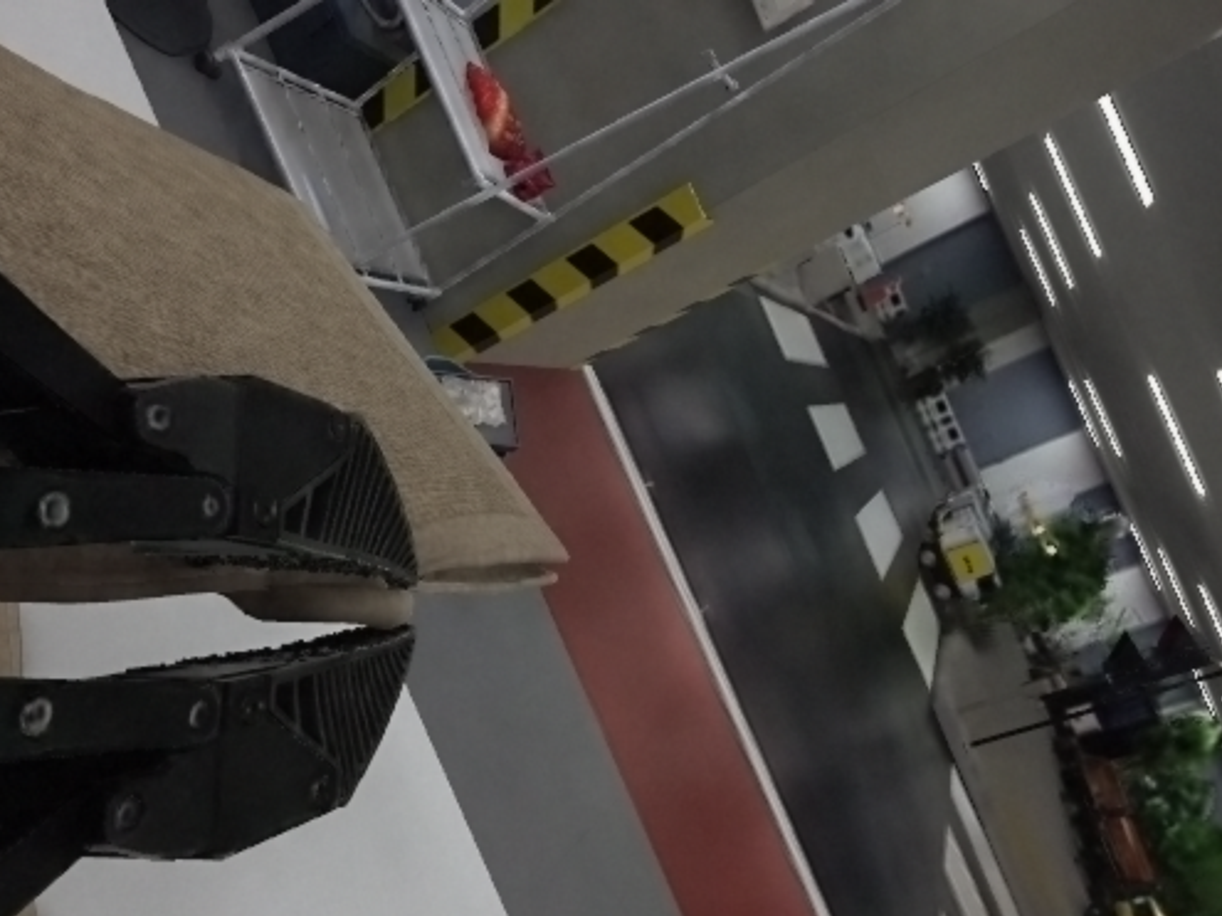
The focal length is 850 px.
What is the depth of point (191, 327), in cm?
19.7
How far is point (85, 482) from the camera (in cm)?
9.7
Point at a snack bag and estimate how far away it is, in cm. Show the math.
Location: (494, 117)
Edges: (482, 69), (512, 157)
Apparent size = √((512 - 482)² + (157 - 69)²) = 93 px
Actual size ≈ 20.8 cm
Depth = focal length × actual size / apparent size = 850 × 20.8 / 93 = 190.1 cm
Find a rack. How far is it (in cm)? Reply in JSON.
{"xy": [433, 43], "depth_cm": 182.1}
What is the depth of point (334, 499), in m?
0.151
